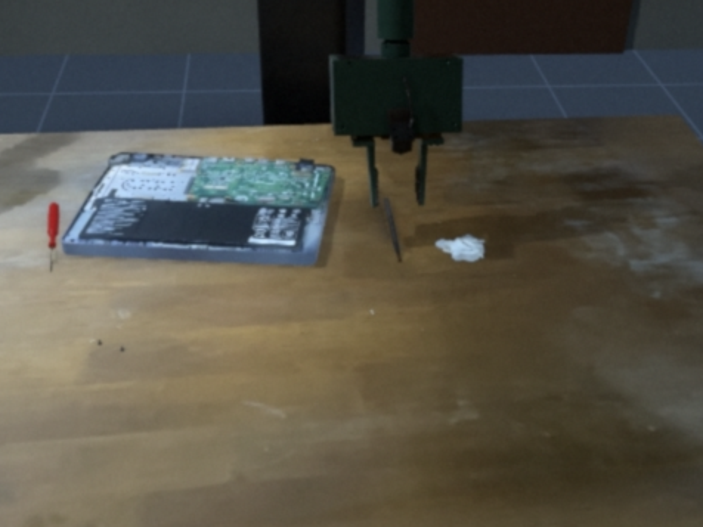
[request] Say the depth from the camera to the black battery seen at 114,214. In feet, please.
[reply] ~4.0 ft.
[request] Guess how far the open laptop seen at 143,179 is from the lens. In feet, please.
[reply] ~4.3 ft.
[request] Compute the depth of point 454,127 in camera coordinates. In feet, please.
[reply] ~3.7 ft.
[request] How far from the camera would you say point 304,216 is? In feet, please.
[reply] ~4.0 ft.
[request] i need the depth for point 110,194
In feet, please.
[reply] ~4.2 ft.
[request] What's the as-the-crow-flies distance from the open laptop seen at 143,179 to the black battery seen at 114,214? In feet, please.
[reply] ~0.3 ft.
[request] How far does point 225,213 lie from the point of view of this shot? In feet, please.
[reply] ~4.0 ft.
